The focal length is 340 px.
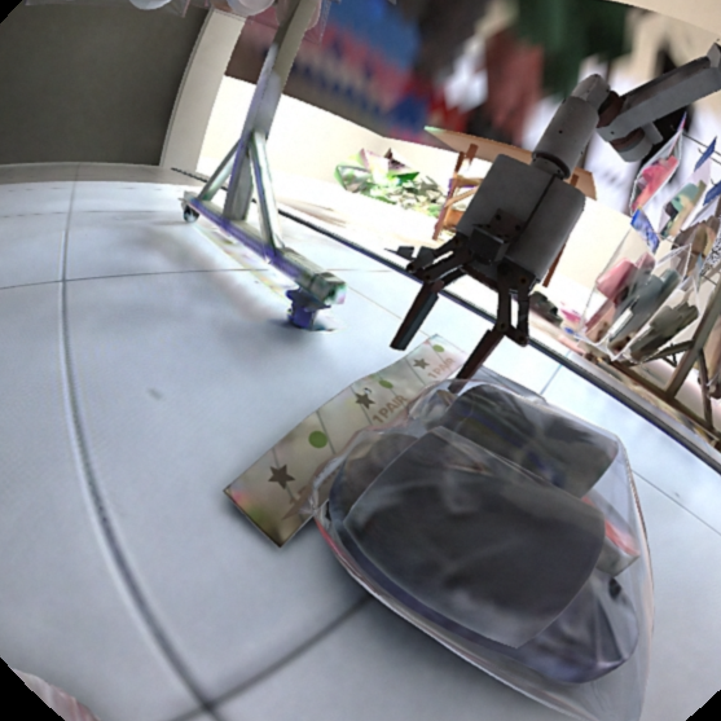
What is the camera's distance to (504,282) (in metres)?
0.241

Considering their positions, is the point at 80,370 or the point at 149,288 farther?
the point at 149,288

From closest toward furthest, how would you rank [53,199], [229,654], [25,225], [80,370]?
[229,654]
[80,370]
[25,225]
[53,199]

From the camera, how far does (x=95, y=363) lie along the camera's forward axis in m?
0.202

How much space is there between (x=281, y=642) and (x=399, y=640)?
5.3 cm

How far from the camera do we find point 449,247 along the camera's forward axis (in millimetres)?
264

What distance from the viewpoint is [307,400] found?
0.840 ft

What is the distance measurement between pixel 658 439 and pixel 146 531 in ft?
2.091

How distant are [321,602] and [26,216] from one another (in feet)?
2.621

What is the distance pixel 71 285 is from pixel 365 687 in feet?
1.391

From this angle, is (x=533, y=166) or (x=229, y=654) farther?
(x=533, y=166)

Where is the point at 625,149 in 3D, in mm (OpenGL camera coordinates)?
(264, 207, -214)

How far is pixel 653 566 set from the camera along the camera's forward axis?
168 mm

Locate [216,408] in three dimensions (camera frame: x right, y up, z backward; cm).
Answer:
(-9.8, -3.3, -21.6)

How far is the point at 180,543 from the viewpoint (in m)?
0.129

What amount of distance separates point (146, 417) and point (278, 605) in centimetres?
13.8

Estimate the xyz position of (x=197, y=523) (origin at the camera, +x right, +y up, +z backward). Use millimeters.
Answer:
(-81, -82, -142)

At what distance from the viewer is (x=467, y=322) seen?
22.14 inches

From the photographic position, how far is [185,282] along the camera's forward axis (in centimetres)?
36.5

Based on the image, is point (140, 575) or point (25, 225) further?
point (25, 225)

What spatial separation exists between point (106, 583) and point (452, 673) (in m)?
0.157

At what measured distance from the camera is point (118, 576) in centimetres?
10.1

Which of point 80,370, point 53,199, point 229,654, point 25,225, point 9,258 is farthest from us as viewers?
point 53,199
